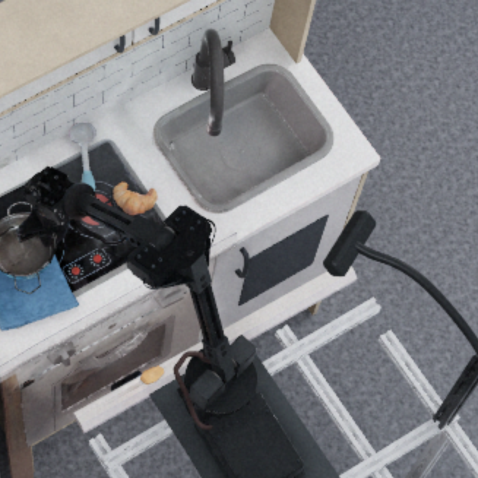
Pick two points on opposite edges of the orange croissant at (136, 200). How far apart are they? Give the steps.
Real size ≈ 6.3 cm
Endpoints: (112, 195), (154, 204)
Apparent size = √((154 − 112)² + (204 − 195)²) = 43 px
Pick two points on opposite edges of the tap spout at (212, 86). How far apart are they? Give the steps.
Real size ≈ 15.6 cm
Endpoints: (209, 27), (216, 135)
Apparent size = √((216 − 209)² + (135 − 27)²) = 108 px
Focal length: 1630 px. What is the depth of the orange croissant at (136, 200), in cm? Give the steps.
Depth = focal length × real size / apparent size = 1630 × 6.3 / 43 = 238.8 cm
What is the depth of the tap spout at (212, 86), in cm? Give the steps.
Depth = focal length × real size / apparent size = 1630 × 15.6 / 108 = 235.4 cm
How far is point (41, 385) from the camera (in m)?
2.45
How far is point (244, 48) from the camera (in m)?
2.51
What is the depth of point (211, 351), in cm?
210.5
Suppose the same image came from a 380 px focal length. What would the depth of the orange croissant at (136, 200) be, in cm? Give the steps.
Depth = focal length × real size / apparent size = 380 × 6.3 / 43 = 55.7 cm
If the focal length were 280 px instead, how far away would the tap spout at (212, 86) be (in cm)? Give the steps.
Depth = focal length × real size / apparent size = 280 × 15.6 / 108 = 40.4 cm
